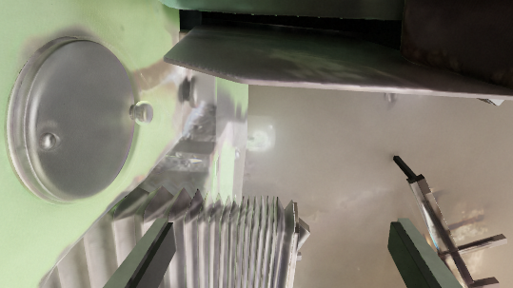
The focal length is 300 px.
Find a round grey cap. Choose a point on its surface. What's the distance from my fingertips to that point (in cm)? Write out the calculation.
Where the fingertips would meet: at (282, 235), depth ≈ 11.5 cm
Round grey cap: at (67, 82), depth ≈ 18.1 cm
Ahead = object depth − fingertip depth = 18.1 − 11.5 = 6.6 cm
Right of the fingertips ≈ -12.9 cm
Down from the fingertips ≈ -6.9 cm
Total distance = √(ahead² + right² + down²) = √(6.6² + (-12.9)² + (-6.9)²) = 16.0 cm
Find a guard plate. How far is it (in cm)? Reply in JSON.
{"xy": [316, 66], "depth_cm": 16.4}
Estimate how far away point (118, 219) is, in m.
0.293
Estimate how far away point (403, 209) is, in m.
1.641
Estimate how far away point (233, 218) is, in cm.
31.2
